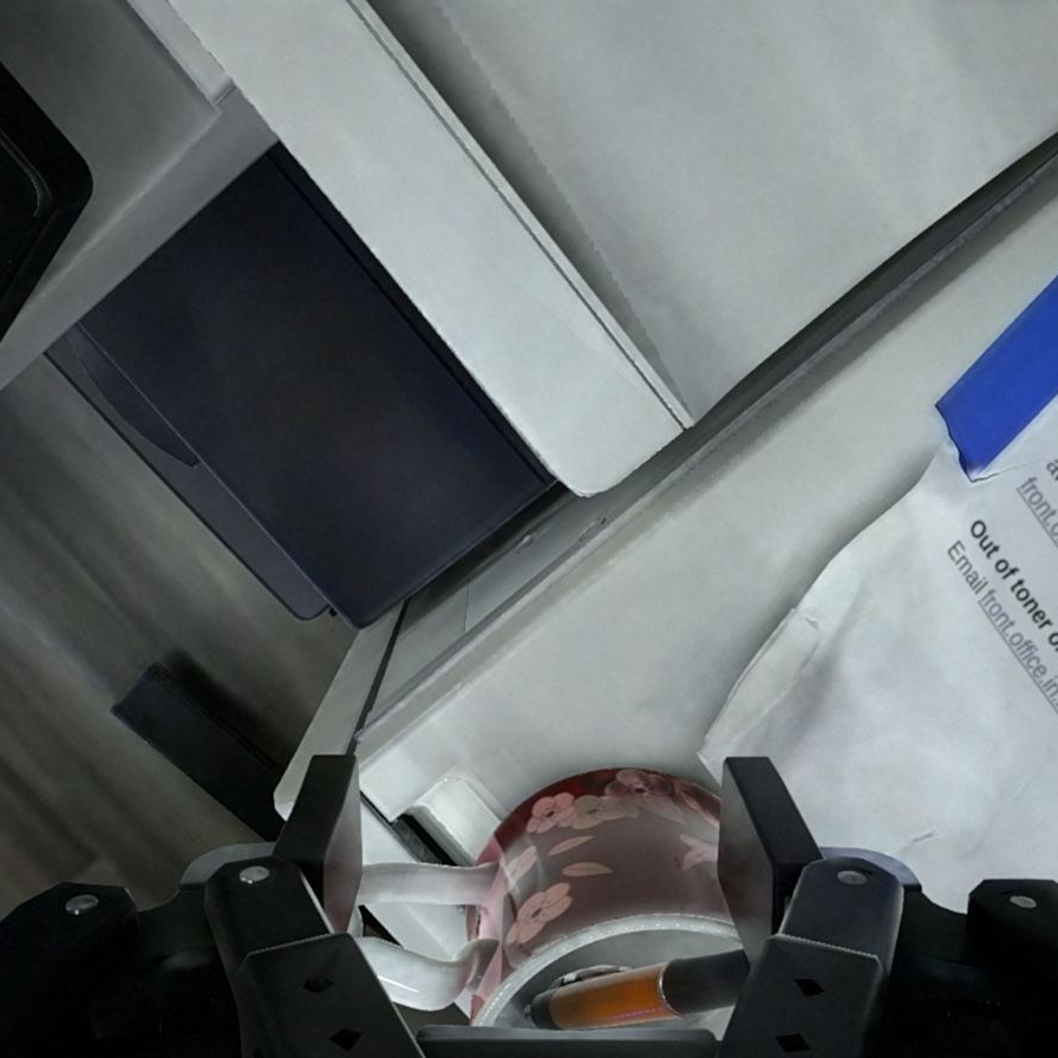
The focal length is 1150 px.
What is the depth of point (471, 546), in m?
0.481
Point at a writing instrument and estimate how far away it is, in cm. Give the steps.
Position in the image: (621, 1005)
Edge pixels: (634, 969), (640, 1022)
Apparent span = sqrt((640 - 634)^2 + (1022 - 969)^2) = 53 px
Physical span: about 1.2 cm
Distance = focal length * physical span / apparent span = 1150 * 1.2 / 53 = 26.0 cm
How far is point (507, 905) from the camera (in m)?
0.288
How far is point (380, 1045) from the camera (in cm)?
10.1
